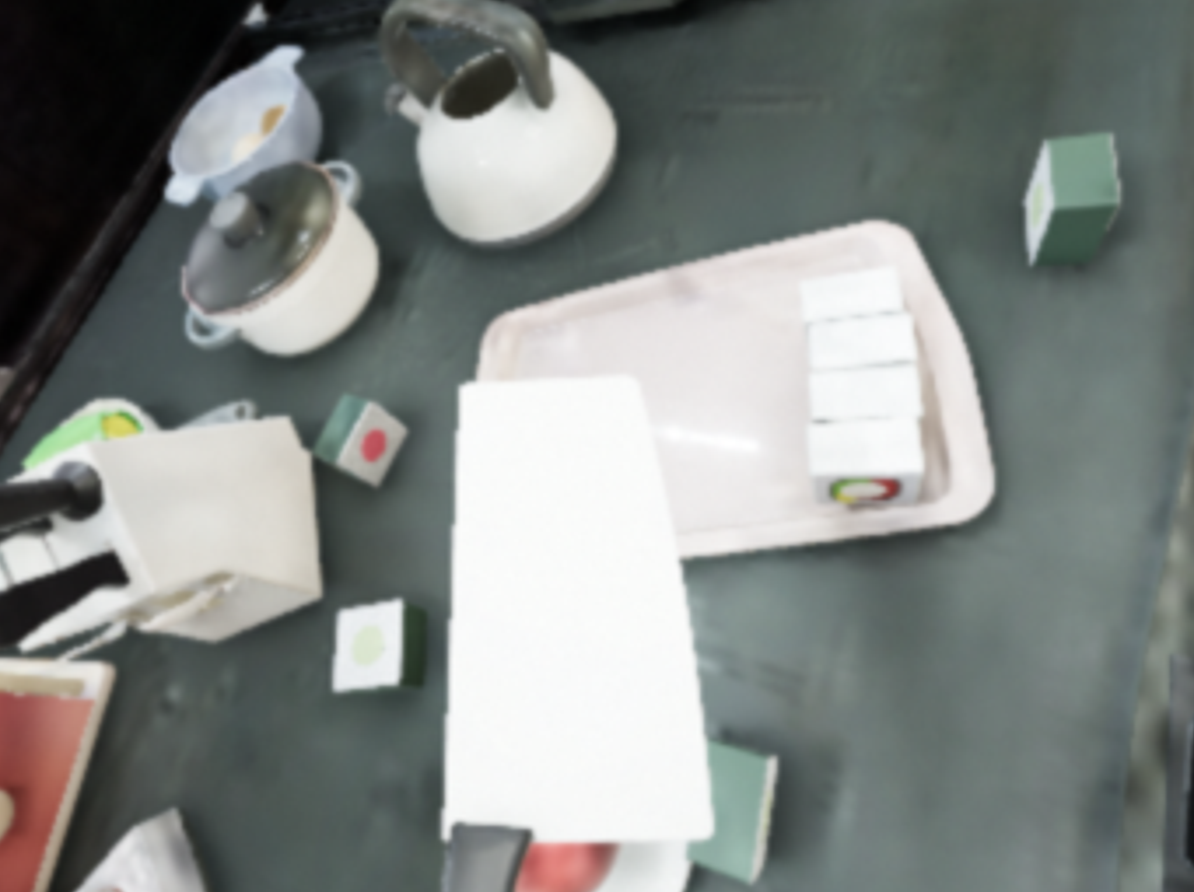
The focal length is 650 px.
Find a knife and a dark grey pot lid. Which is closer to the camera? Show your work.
Knife: at (572, 722), depth ≈ 13.2 cm
Dark grey pot lid: at (239, 229), depth ≈ 38.6 cm
Compare the depths: 13.2 < 38.6
Answer: knife
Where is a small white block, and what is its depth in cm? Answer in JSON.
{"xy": [901, 393], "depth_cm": 24.2}
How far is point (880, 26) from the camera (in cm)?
37.0
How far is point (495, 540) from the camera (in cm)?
15.0
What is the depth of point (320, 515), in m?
0.375
